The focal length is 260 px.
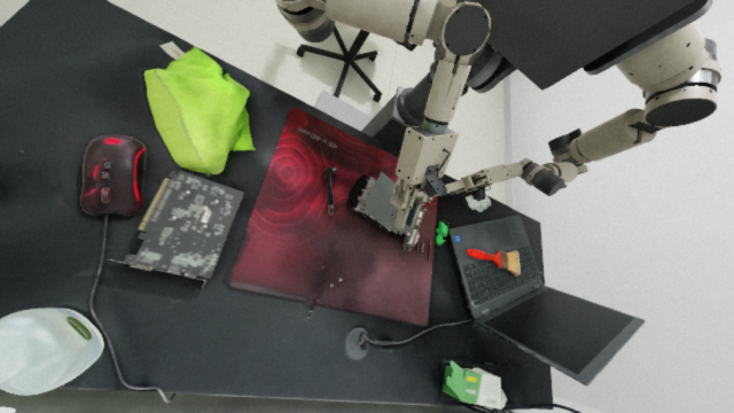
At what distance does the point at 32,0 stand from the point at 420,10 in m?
0.600

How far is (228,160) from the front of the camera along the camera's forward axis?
489 millimetres

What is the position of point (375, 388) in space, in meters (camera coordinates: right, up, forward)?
(0.017, -0.361, 0.516)

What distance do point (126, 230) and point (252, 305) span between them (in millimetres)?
222

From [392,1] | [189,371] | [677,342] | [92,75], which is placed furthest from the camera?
[677,342]

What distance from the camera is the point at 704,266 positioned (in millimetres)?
1180

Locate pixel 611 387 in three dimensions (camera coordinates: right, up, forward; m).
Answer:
(1.225, -0.904, 1.300)

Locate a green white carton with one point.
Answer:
(460, 386)

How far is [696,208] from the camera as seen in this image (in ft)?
4.142

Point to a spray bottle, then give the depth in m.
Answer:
[25, 340], 0.244 m

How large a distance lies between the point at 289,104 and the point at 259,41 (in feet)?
3.849

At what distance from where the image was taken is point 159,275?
15.67 inches

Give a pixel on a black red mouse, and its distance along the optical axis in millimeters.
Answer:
(108, 185), 373 millimeters

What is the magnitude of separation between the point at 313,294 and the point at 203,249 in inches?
8.12

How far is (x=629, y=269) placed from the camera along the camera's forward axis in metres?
1.397

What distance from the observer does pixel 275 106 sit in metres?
0.564

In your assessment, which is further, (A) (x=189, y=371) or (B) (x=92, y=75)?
(B) (x=92, y=75)

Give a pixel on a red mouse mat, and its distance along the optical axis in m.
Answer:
[376, 280], 0.573 m

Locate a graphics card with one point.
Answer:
(185, 223)

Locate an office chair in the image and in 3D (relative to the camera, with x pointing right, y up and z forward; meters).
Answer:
[350,54], at (-0.099, 0.906, 1.548)

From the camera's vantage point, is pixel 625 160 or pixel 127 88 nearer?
pixel 127 88

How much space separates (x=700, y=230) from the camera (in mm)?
1229

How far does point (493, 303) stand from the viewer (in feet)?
2.335
